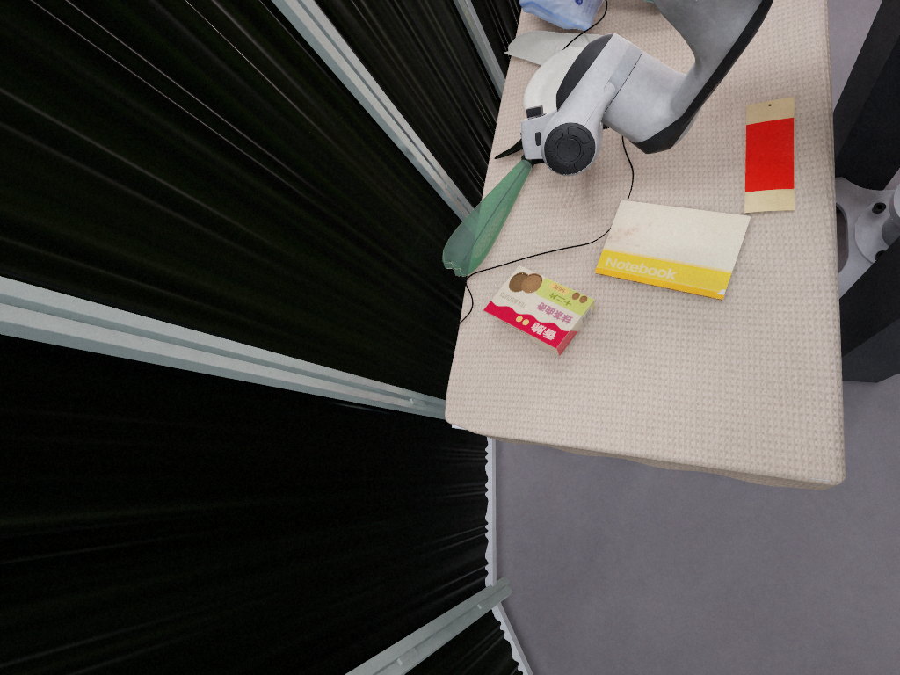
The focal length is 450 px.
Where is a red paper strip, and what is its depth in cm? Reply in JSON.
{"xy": [772, 163], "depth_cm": 76.6}
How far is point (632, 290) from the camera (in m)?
0.816
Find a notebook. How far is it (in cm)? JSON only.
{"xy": [682, 254], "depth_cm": 78.6}
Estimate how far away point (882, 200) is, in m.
1.112
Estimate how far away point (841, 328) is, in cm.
102.6
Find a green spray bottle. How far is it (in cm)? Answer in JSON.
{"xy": [485, 227], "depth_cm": 90.8}
